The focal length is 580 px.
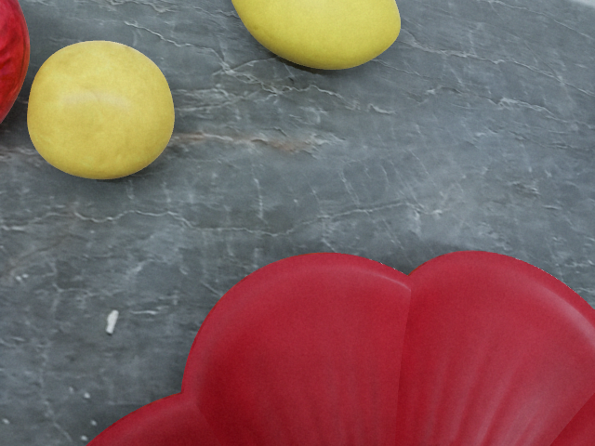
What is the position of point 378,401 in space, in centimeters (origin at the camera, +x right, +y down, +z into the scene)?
(2.9, 6.4, 20.9)

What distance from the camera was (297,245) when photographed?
258mm

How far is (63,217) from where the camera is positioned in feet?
0.761

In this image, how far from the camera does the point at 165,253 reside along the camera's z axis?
237 mm

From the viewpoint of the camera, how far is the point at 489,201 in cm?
31.0

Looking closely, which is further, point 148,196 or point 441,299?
point 148,196

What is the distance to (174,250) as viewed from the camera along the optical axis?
0.782 ft

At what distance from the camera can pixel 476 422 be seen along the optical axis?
223 millimetres

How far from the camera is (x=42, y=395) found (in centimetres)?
19.4

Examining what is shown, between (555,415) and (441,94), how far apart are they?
199 mm

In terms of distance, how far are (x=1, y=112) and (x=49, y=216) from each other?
4.3 cm

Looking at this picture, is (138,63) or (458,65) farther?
(458,65)

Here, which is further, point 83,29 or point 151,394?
point 83,29

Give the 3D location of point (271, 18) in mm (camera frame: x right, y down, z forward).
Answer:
(-12, -98, 279)

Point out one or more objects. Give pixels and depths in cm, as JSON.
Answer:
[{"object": "yellow pear", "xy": [123, 132], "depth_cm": 21.6}]

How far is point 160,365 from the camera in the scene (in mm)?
211

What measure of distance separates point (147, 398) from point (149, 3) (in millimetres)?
216

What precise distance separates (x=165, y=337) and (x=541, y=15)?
37.7 centimetres
